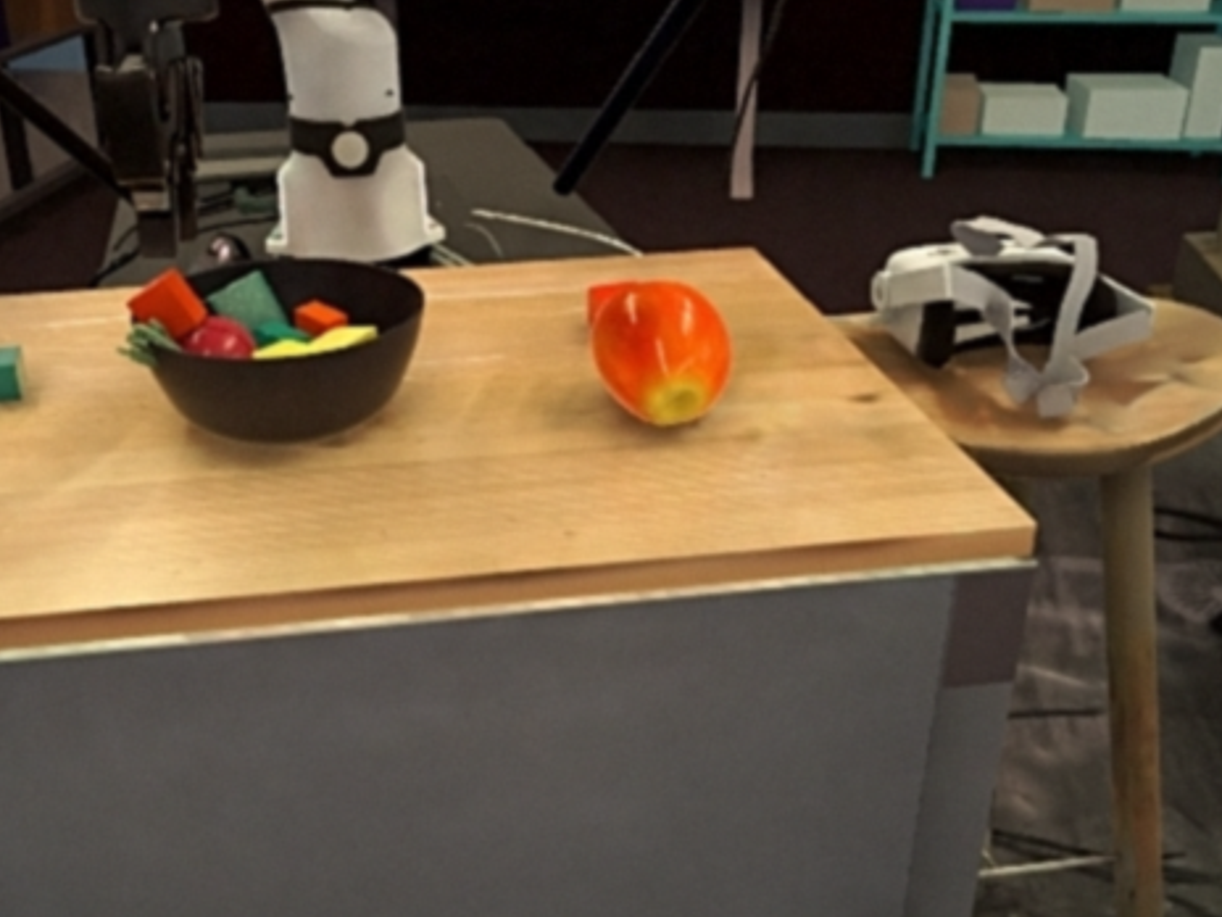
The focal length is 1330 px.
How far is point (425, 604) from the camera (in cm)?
63.4
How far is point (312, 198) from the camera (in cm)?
132.9
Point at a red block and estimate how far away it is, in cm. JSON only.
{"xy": [169, 293], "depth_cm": 75.5}
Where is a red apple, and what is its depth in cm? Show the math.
Position in the image: (680, 359)
Edges: (629, 286), (695, 417)
Size in the image = √((695 - 629)² + (417 - 286)²) = 147 px
Actual size ≈ 8.4 cm
Distance from the camera = focal length · actual size / size in the image = 1330 · 8.4 / 147 = 76.0 cm
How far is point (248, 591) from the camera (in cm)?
62.2
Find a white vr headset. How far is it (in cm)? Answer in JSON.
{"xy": [1028, 267], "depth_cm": 111.8}
